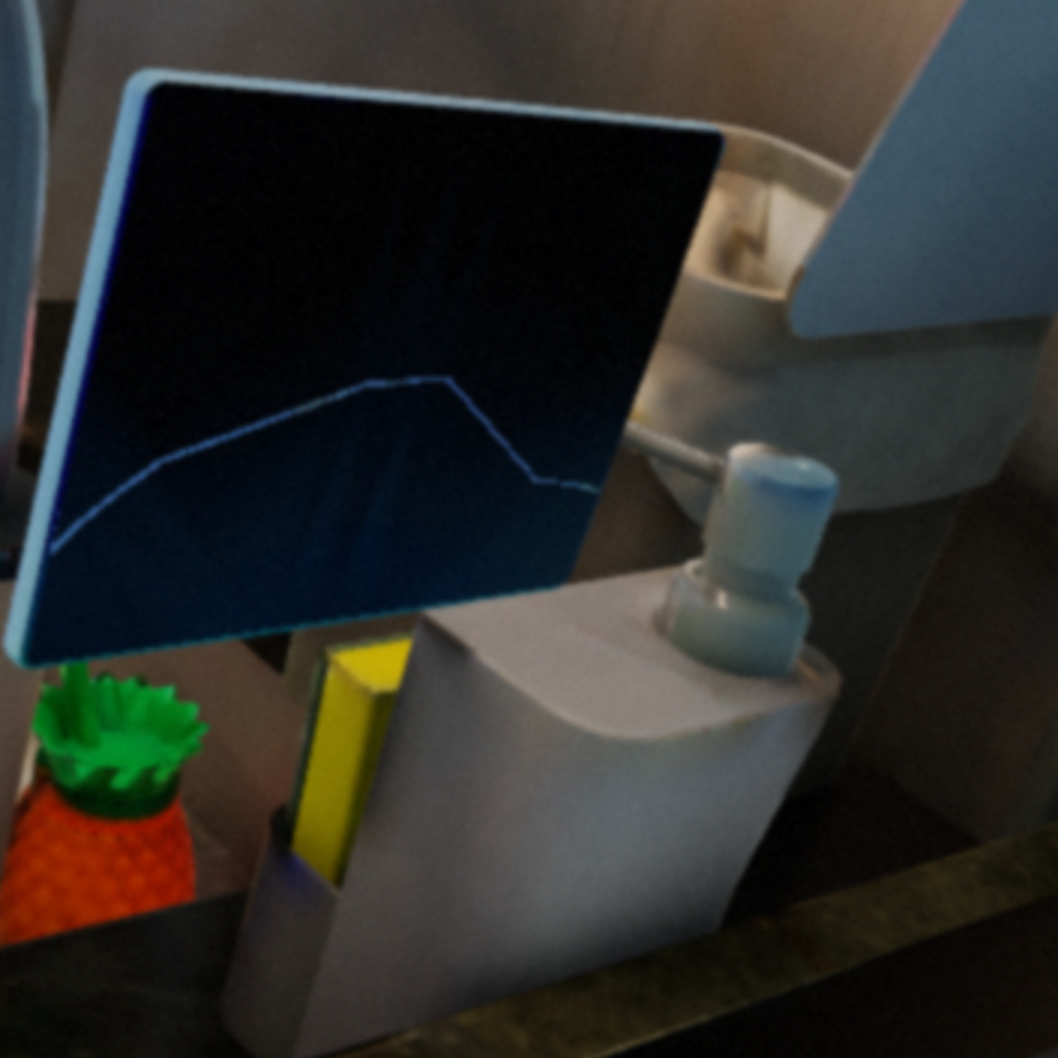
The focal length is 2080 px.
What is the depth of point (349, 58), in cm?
101.7
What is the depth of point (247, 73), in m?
1.076
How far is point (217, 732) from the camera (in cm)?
84.7
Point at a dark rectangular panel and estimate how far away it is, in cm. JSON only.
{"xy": [331, 277], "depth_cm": 31.0}
